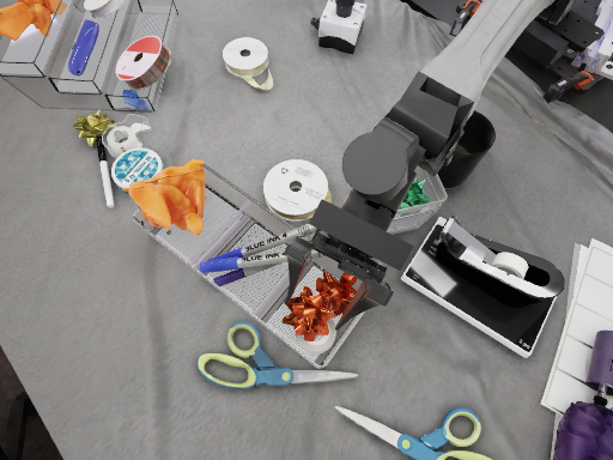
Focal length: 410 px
### So is the spot at (376, 248) further from the camera than 0.15 meters, would you say?
Yes

### Could you estimate how far the white ribbon spool located at (240, 62) is from the camera? Tell me briefly.
About 0.745 meters.

### Judge whether the black tape dispenser located at (456, 252) lies more than 0.3 meters away from the camera.
Yes

### In terms of depth, which comes first from the camera: the spot at (346, 279) or the spot at (560, 176)? Tell me briefly.
The spot at (346, 279), I think.

### From the camera's point of view, is the spot at (225, 83) or the spot at (22, 234) farther away? Answer in a sentence.
That would be the spot at (225, 83).

